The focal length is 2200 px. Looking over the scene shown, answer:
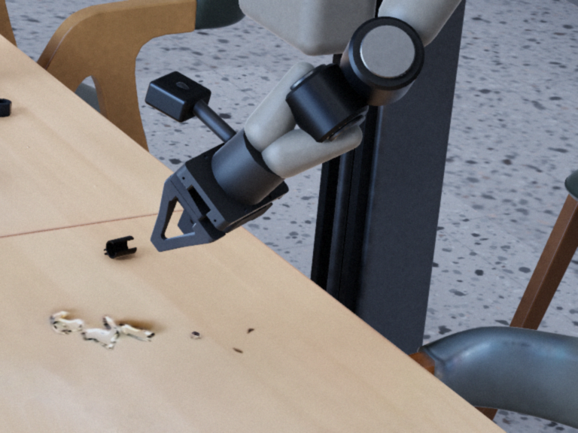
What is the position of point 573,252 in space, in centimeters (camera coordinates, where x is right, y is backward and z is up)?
(44.7, -346.2, -5.7)

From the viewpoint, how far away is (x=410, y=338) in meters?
2.637

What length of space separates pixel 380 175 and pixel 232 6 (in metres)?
0.800

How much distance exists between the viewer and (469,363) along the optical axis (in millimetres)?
2199

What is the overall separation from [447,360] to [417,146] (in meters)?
0.402

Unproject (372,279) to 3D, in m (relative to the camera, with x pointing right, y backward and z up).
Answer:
(0.097, -2.571, -0.073)

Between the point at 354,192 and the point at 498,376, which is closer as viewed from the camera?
the point at 498,376

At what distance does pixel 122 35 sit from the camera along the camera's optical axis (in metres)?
3.156

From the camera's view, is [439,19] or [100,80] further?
[100,80]

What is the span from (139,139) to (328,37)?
920mm

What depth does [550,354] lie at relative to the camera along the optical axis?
7.213 ft

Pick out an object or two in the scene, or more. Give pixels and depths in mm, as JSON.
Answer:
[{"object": "small black cable clip", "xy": [117, 247], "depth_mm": 2212}]

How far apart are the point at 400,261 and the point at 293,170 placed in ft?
2.466

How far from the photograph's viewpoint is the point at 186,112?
6.156 feet

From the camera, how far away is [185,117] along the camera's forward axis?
6.169 feet

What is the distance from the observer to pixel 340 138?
1842 millimetres

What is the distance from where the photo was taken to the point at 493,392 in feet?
7.279

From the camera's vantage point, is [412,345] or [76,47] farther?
[76,47]
